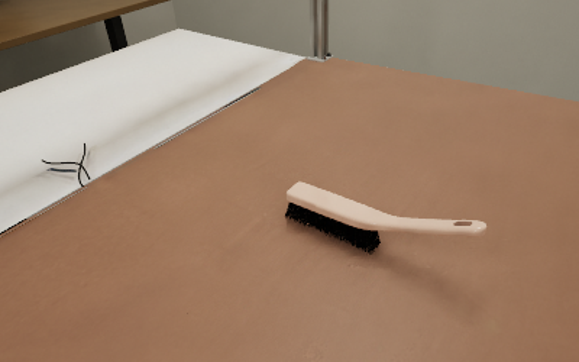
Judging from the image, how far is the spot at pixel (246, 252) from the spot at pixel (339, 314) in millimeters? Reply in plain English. I'd say 165 mm.
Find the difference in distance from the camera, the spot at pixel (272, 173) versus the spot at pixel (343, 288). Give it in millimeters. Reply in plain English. About 231 mm further away.
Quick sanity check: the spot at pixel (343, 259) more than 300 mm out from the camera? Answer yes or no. yes
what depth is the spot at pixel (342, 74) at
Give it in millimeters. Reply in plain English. Roughly 1171 mm from the viewpoint.
